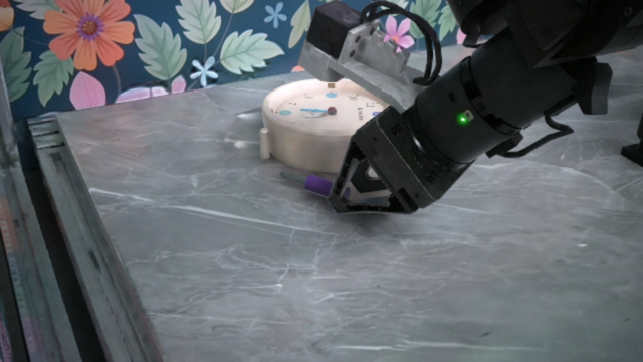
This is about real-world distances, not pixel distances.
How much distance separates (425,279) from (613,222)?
170 millimetres

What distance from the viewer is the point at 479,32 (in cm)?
43.7

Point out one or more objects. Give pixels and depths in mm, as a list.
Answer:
- purple rod (316, 185): 536 mm

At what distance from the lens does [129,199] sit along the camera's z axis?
0.532 meters

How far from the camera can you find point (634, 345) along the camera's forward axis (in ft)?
1.316

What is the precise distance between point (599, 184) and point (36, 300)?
0.458 meters

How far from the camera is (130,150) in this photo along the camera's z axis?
60.5cm

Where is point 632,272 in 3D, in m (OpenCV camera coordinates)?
(0.213, 0.062, 0.463)

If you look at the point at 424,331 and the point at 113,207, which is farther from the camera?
the point at 113,207

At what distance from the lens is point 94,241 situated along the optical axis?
52.3 cm

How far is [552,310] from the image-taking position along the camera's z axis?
42.7 centimetres

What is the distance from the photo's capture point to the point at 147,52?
728mm

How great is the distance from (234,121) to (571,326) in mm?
374

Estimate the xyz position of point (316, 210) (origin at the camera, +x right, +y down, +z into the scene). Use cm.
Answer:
(-0.4, 2.3, 52.3)

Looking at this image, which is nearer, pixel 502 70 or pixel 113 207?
pixel 502 70

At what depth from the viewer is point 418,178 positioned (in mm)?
423

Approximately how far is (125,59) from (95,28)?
0.147 feet

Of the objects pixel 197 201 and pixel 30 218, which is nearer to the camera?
pixel 197 201
